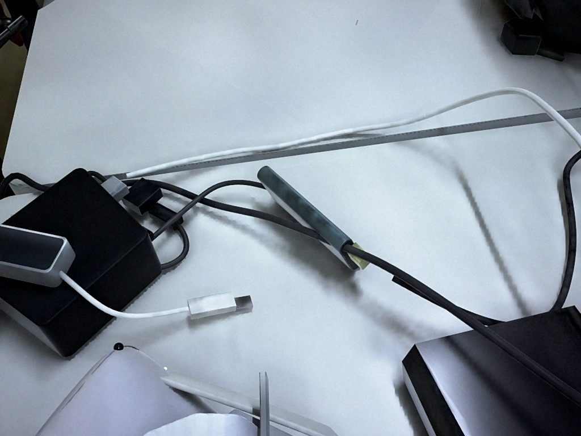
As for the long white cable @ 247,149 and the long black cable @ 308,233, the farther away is the long white cable.
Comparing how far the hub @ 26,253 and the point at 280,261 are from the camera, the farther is the point at 280,261.
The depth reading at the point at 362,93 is sixty-four centimetres.
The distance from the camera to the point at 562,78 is sixty-three centimetres.
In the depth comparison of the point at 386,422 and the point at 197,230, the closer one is the point at 386,422.
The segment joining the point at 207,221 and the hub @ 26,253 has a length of sixteen centimetres.
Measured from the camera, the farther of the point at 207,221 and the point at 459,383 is the point at 207,221.
